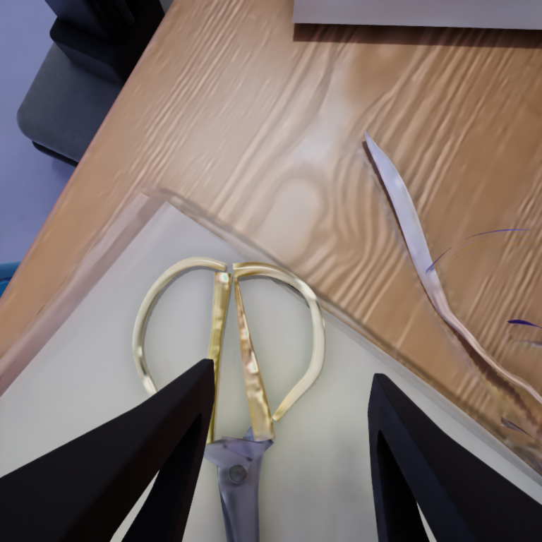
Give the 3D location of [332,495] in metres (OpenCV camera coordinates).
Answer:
(0.029, 0.106, 0.197)

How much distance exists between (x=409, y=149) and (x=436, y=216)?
0.037 m

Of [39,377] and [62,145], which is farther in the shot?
[62,145]

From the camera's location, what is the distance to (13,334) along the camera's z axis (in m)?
0.211

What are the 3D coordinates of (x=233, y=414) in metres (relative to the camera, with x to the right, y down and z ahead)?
(-0.018, 0.069, 0.201)

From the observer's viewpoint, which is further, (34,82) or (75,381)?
(34,82)

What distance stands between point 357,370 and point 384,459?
4.04 inches

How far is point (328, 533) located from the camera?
196mm

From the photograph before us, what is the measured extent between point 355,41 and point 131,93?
120 mm

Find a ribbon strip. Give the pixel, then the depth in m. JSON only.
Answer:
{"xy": [432, 281], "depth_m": 0.207}

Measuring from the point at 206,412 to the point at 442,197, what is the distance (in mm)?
163

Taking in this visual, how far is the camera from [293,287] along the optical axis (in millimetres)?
210

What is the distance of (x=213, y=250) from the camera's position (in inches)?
8.17

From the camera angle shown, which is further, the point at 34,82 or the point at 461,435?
the point at 34,82

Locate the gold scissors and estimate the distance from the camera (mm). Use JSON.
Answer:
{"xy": [238, 501], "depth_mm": 193}

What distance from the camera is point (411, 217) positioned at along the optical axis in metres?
0.207

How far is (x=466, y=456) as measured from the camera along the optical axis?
0.231 ft

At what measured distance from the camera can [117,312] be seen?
0.676 ft

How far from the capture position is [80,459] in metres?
0.063

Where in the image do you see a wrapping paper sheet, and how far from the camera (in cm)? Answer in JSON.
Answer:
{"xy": [82, 291], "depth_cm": 20.8}
